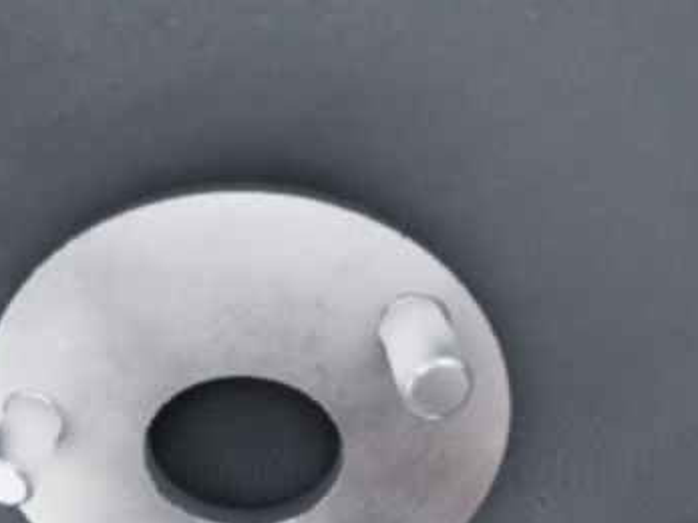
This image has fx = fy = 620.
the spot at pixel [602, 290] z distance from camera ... 14.8 centimeters.
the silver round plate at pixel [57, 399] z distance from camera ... 13.3 centimeters.
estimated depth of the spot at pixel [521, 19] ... 12.1 centimeters.
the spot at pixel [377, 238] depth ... 12.7 centimeters.
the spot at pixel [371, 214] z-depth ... 12.9 centimeters.
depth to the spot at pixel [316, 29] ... 11.7 centimeters.
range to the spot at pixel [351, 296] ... 13.2 centimeters.
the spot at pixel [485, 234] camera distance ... 13.9 centimeters.
